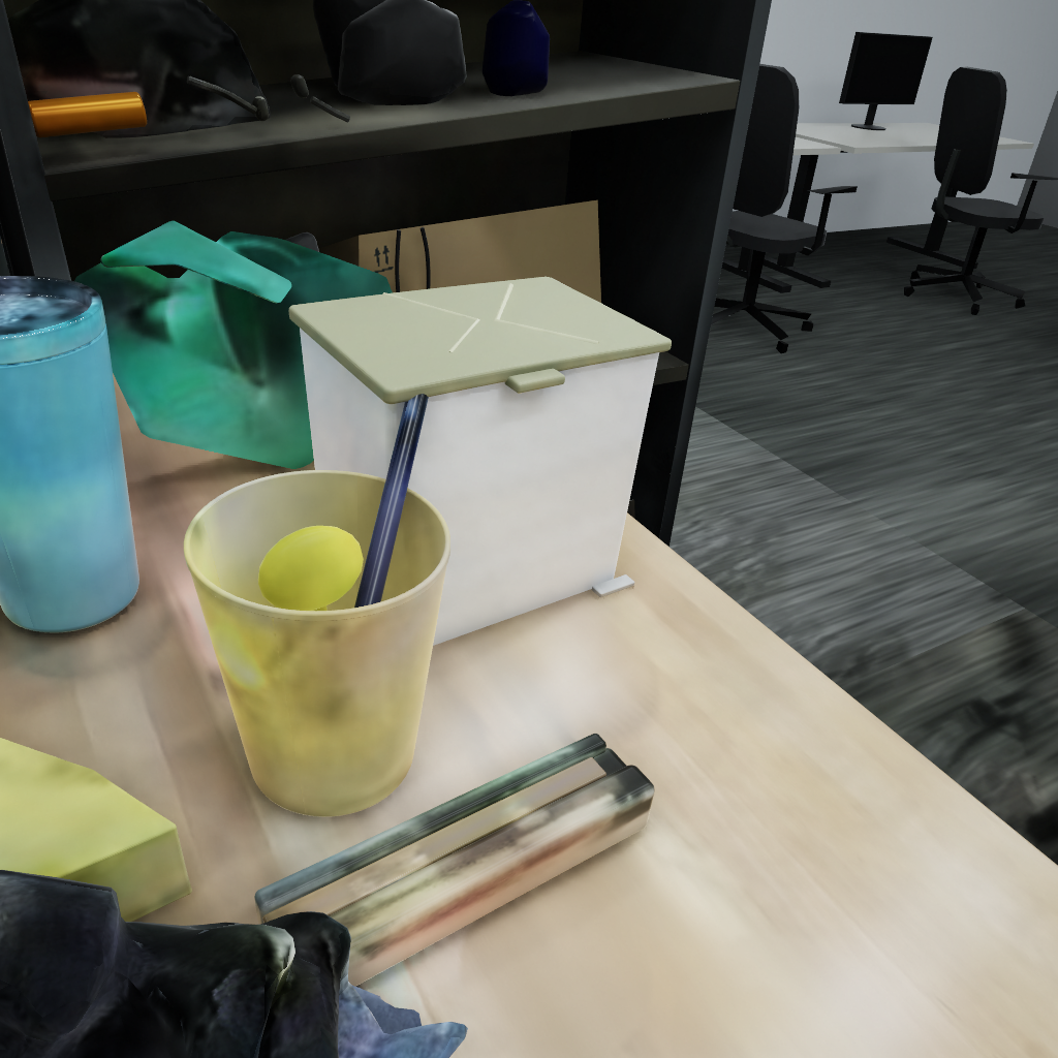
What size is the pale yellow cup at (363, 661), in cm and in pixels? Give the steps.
Physical size ~ 13.8 cm
Edge pixels: (304, 471), (401, 782)
Apparent size = sqrt((401 - 304)**2 + (782 - 471)**2) = 326 px
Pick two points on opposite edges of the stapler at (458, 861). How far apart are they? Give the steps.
Physical size ~ 4.4 cm
Edge pixels: (433, 807), (484, 915)
Apparent size = sqrt((484 - 433)**2 + (915 - 807)**2) = 119 px
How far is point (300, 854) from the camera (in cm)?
34.9
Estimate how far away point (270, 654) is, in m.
0.305
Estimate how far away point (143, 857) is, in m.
0.309
